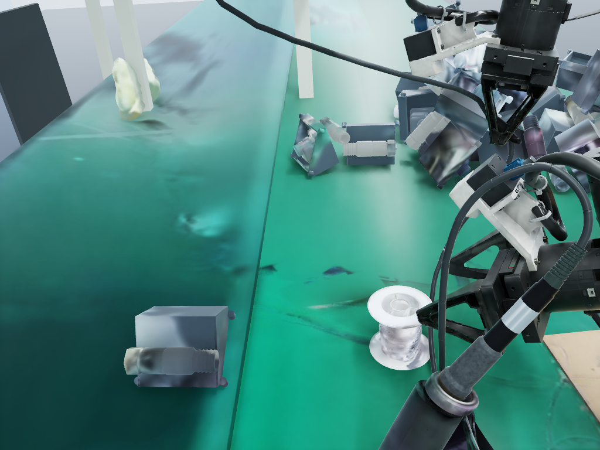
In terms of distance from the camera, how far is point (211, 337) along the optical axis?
0.569m

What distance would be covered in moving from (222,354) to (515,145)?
569 mm

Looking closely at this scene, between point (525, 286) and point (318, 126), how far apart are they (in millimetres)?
575

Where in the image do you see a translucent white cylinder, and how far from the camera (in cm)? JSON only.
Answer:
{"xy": [373, 150], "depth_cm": 95.3}

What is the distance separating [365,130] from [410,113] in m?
0.160

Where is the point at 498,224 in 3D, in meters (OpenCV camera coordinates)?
(0.162, -0.001, 0.451)

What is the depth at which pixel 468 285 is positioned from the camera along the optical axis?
0.457 metres

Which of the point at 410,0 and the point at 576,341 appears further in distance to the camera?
the point at 576,341

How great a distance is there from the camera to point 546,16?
504 mm

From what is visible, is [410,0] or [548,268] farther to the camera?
[410,0]

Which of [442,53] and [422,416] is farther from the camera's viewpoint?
[442,53]

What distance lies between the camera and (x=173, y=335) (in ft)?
1.879

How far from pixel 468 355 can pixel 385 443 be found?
0.318 feet

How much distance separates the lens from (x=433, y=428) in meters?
0.386

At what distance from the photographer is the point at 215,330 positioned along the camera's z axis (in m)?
0.568

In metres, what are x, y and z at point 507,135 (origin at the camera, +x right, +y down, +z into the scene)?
(0.216, -0.093, 0.576)

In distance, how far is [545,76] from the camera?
0.508 meters

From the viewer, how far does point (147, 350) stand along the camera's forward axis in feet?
1.797
